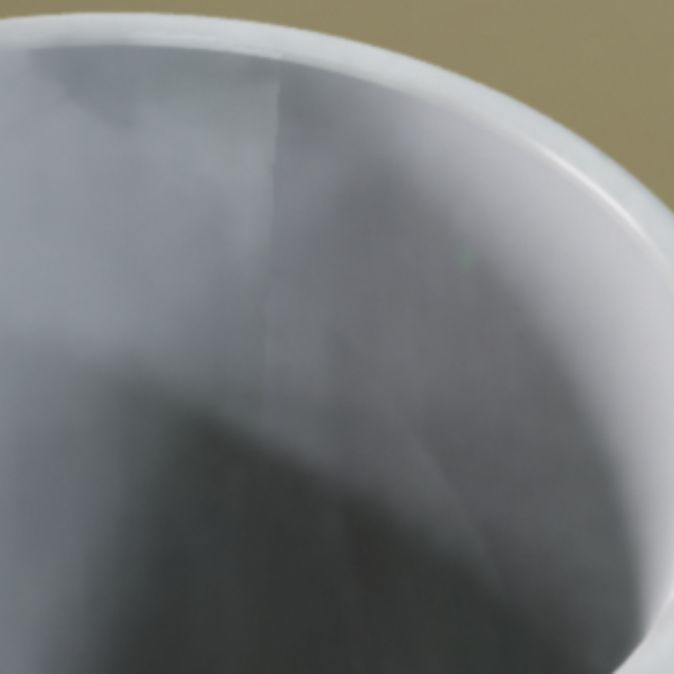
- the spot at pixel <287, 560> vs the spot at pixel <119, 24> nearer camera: the spot at pixel <119, 24>
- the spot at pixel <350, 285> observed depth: 13.4 cm
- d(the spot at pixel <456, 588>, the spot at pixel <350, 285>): 3.0 cm
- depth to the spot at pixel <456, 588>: 14.0 cm
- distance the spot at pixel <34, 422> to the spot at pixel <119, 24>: 4.2 cm
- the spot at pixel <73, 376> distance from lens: 14.5 cm
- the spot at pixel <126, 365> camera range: 14.5 cm
